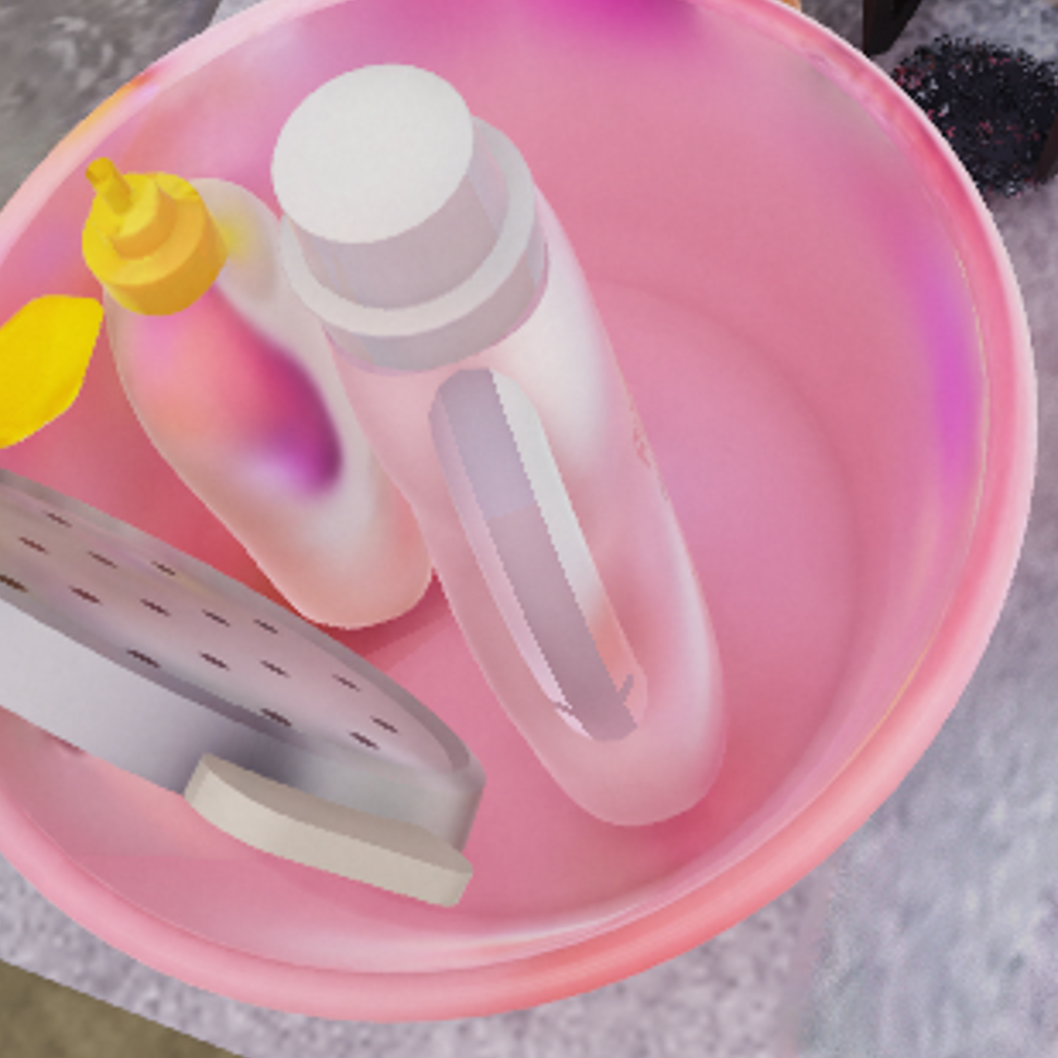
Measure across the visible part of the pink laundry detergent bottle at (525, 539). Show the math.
Real size ≈ 6.9 cm
Opposite edges: (441, 581), (660, 474)
Size in the image = √((660 - 441)² + (581 - 474)²) = 244 px
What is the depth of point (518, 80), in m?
0.64
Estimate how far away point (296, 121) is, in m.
0.41
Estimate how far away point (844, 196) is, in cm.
58.6
